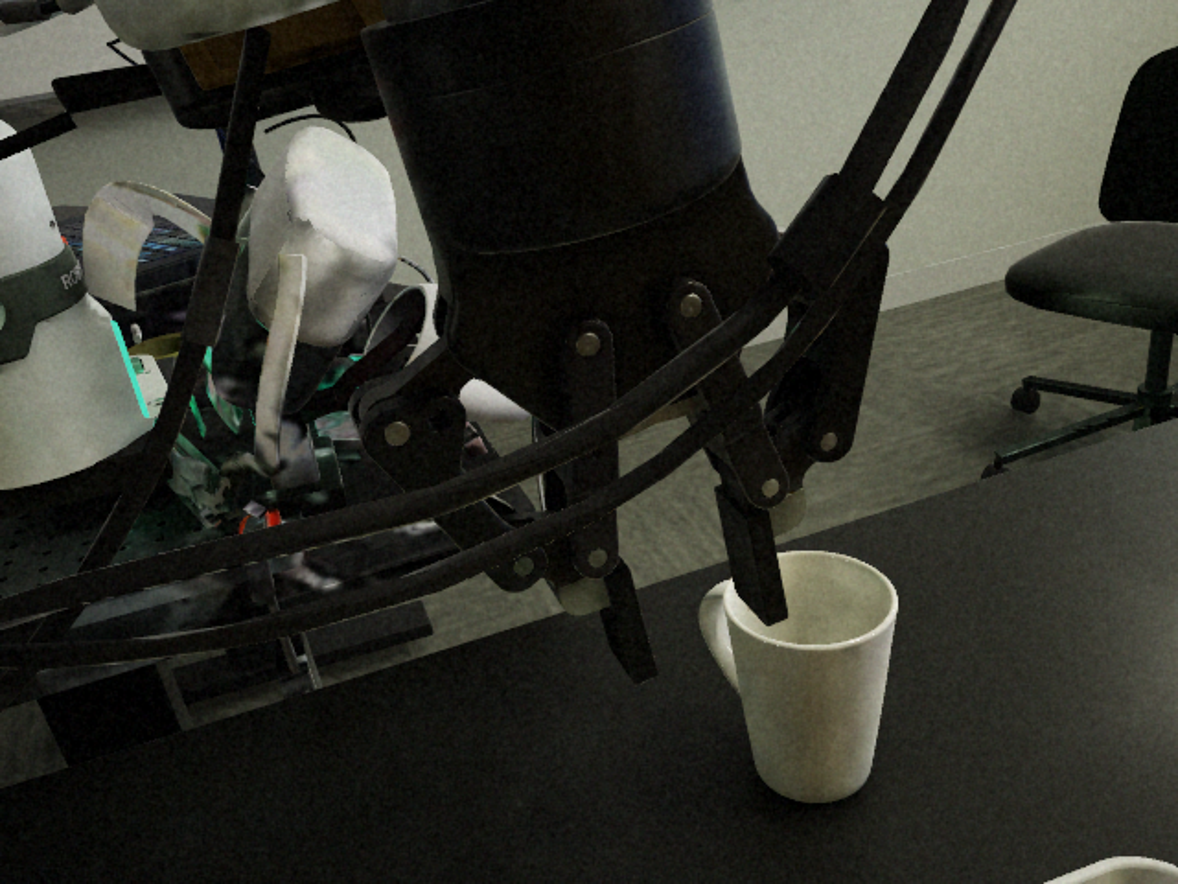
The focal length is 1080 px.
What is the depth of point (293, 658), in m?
0.69
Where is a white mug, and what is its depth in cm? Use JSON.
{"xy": [814, 652], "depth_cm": 48.8}
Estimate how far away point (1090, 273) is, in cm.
195.9
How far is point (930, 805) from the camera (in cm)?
53.8
